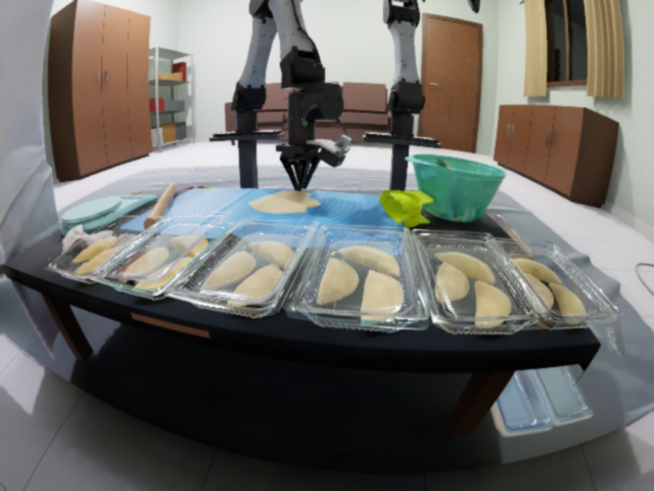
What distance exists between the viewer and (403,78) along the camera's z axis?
2.053 ft

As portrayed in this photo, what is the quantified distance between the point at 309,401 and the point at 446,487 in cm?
25.6

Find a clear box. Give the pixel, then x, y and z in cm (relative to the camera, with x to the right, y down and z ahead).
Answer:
[269,251], at (-6.7, 0.7, 32.8)

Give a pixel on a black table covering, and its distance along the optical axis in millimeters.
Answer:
[499, 350], 211 millimeters

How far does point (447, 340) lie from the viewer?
0.23 metres

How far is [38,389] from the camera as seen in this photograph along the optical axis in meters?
0.33

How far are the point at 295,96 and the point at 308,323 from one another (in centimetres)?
44.7

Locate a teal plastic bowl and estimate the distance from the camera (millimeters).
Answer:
[454,197], 449 millimeters

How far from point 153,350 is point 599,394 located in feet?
3.04

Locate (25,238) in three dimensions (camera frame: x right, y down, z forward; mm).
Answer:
(-615, -14, 353)

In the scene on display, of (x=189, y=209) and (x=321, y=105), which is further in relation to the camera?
(x=189, y=209)

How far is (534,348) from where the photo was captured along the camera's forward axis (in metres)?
0.21

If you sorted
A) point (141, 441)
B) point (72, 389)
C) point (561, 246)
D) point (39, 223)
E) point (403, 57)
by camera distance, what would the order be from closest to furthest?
point (141, 441), point (72, 389), point (39, 223), point (403, 57), point (561, 246)

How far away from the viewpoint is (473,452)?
31.5 centimetres

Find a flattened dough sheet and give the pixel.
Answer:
(287, 204)

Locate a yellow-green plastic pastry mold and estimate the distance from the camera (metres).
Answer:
(412, 216), 0.447 metres

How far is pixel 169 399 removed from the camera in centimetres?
39.2

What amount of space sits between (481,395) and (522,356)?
0.409 feet

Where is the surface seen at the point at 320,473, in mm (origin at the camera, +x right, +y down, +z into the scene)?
(-9, 316, 313)

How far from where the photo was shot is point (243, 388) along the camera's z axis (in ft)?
1.43

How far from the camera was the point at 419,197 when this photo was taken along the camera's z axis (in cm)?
48.2

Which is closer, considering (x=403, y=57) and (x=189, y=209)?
(x=189, y=209)
